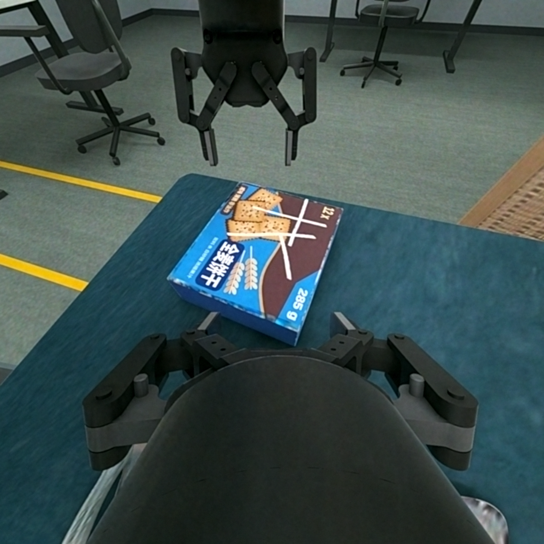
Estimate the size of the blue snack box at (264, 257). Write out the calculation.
Actual size ≈ 14.2 cm
Edges: (199, 234), (319, 277)
Apparent size = √((319 - 199)² + (277 - 234)²) = 127 px
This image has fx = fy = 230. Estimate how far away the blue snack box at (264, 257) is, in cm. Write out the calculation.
Distance from the camera = focal length · actual size / apparent size = 230 · 14.2 / 127 = 25.7 cm
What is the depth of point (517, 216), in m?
0.425
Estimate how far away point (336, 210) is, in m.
0.277
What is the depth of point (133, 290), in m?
0.280
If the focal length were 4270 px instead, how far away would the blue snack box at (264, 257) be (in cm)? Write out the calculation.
Distance from the camera = focal length · actual size / apparent size = 4270 · 14.2 / 127 = 477.4 cm
